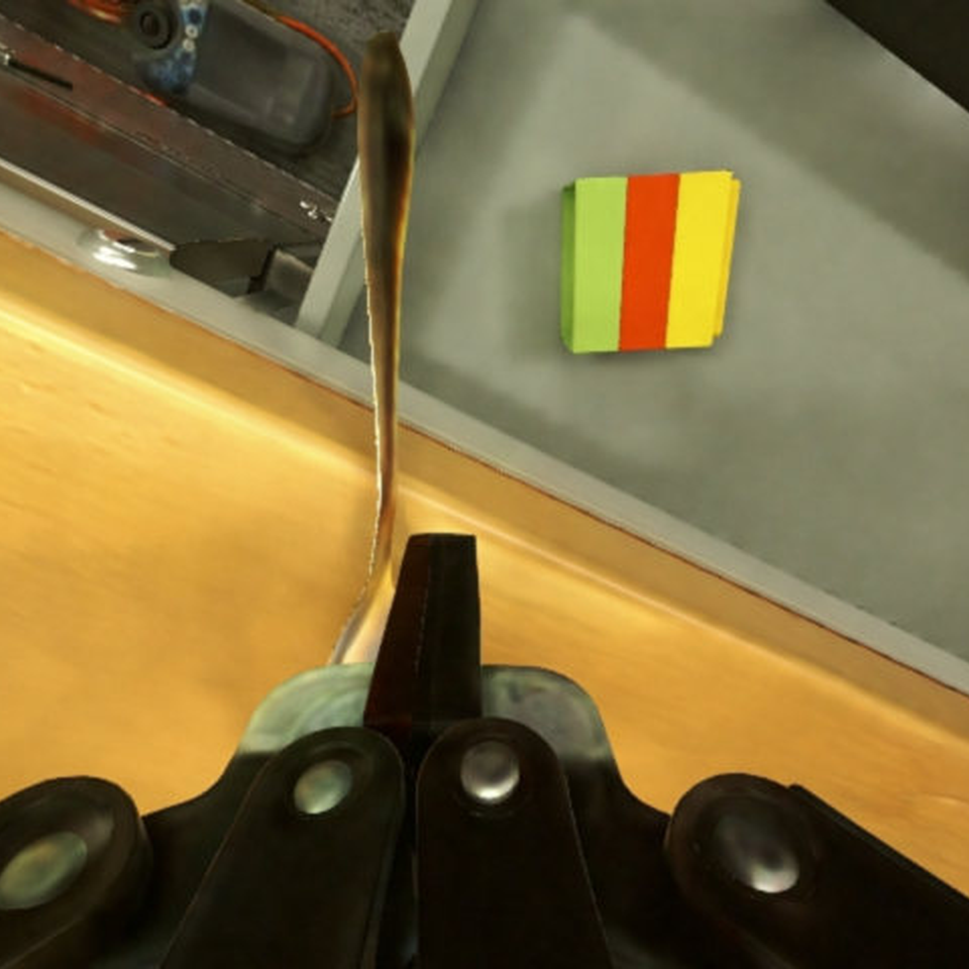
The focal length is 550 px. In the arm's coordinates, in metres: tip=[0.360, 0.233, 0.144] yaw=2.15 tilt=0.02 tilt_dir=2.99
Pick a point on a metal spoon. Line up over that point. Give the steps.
Metal spoon: pixel (380, 208)
Where the gripper would land: (459, 353)
Offset right in the image ≈ -0.013 m
Offset up in the image ≈ 0.055 m
Image right, in the arm's axes = (cos(yaw), sin(yaw)) = (cos(2.15), sin(2.15)) = (-0.547, 0.837)
Image up, in the arm's axes = (-sin(yaw), cos(yaw)) = (-0.837, -0.547)
Move = offset right × image right + offset up × image up = -0.013 × (-0.547, 0.837) + 0.055 × (-0.837, -0.547) = (-0.039, -0.041) m
Goal = tip + move = (0.360, 0.233) + (-0.039, -0.041) = (0.321, 0.192) m
Distance to move = √((-0.039)² + (-0.041)²) = 0.057 m
Lined up to begin with (within 0.02 m)? 0.057 ≥ 0.02, so no
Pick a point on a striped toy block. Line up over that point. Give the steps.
Striped toy block: pixel (651, 324)
Where the gripper would land: (459, 353)
Offset right in the image ≈ 0.078 m
Offset up in the image ≈ 0.017 m
Image right, in the arm's axes = (cos(yaw), sin(yaw)) = (cos(2.15), sin(2.15)) = (-0.547, 0.837)
Image up, in the arm's axes = (-sin(yaw), cos(yaw)) = (-0.837, -0.547)
Move = offset right × image right + offset up × image up = 0.078 × (-0.547, 0.837) + 0.017 × (-0.837, -0.547) = (-0.057, 0.056) m
Goal = tip + move = (0.360, 0.233) + (-0.057, 0.056) = (0.303, 0.289) m
Distance to move = √((-0.057)² + 0.056²) = 0.080 m
Lined up to begin with (within 0.02 m)? 0.080 ≥ 0.02, so no
